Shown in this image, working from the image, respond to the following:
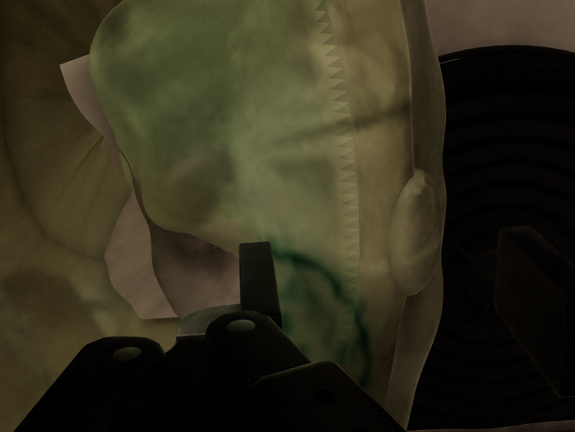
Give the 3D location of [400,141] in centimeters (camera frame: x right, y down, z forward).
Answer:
(2.6, -1.7, 16.7)

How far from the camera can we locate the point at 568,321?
0.431 feet

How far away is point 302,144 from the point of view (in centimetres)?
16.8

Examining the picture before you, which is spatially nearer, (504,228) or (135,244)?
(504,228)

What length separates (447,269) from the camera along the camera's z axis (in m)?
0.417

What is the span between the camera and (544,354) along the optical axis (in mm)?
143

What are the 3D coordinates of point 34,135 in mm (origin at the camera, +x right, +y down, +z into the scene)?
(-126, -40, 353)

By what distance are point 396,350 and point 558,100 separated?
7.93 inches

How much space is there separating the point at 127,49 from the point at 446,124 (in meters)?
0.200

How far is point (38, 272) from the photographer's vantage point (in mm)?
343

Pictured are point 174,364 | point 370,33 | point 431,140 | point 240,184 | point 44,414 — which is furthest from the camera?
point 431,140

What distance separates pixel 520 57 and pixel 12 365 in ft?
0.893

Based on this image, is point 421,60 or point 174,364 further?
point 421,60

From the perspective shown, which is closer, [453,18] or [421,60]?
[421,60]

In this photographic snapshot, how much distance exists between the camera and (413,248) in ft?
0.572

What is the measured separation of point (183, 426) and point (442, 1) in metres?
0.287

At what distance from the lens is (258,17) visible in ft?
0.554

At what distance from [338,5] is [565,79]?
238 mm

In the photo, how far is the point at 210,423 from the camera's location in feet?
0.387

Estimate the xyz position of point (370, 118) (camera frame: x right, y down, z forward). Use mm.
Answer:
(19, -22, 163)

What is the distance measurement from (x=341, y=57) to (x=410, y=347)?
9.5cm

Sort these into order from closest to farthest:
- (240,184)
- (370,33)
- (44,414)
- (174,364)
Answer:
(44,414), (174,364), (370,33), (240,184)

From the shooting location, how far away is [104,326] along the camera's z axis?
1.090ft
